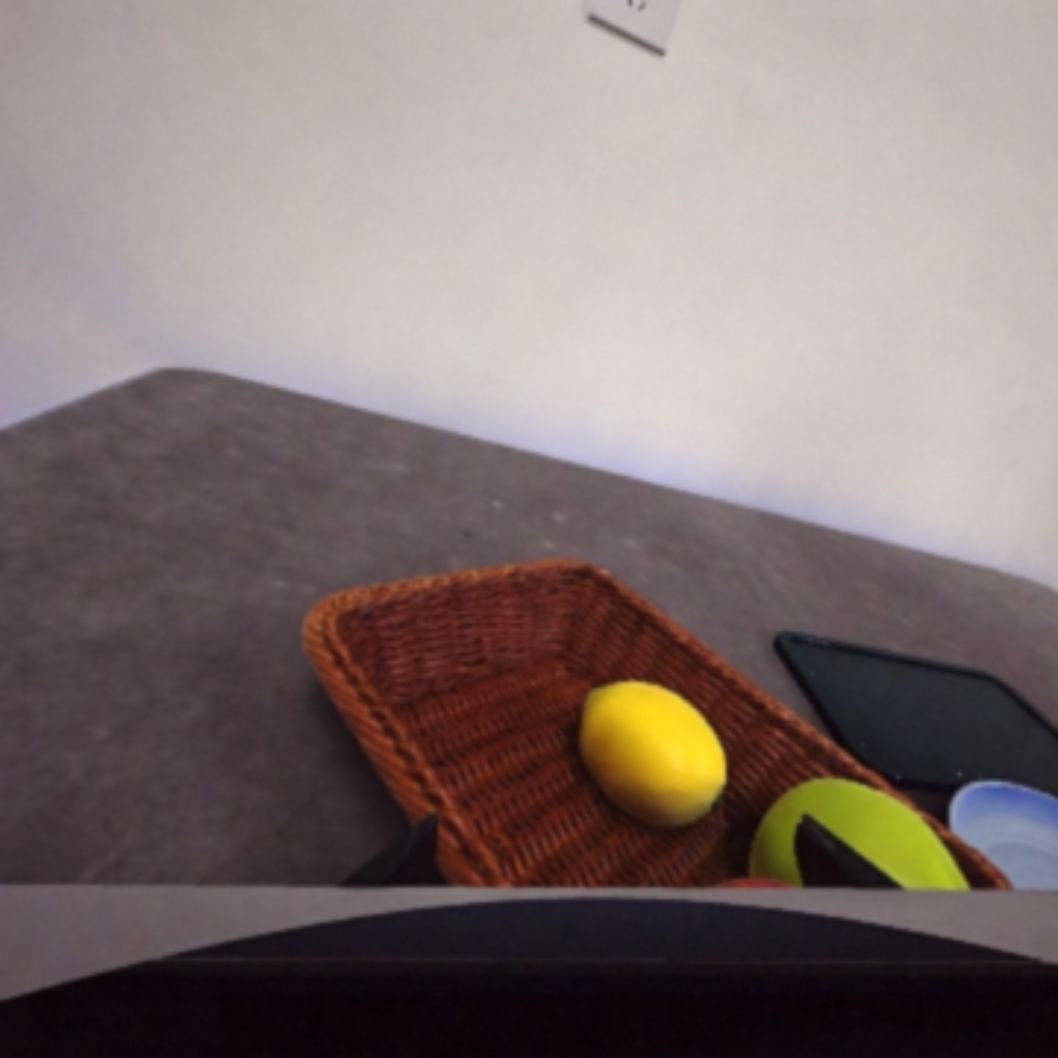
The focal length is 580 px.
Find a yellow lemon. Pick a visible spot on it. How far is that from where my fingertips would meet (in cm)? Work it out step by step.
Where the fingertips would meet: at (621, 843), depth: about 13.9 cm
Yellow lemon: at (662, 733), depth: about 25.6 cm
Ahead = object depth - fingertip depth = 25.6 - 13.9 = 11.7 cm
Right of the fingertips: about 2.2 cm
Down from the fingertips: about 1.5 cm
Straight-line distance = sqrt(ahead^2 + right^2 + down^2) = sqrt(11.7^2 + 2.2^2 + 1.5^2) = 12.0 cm
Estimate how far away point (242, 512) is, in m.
0.426
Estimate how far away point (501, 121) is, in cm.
62.3
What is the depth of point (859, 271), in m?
0.764
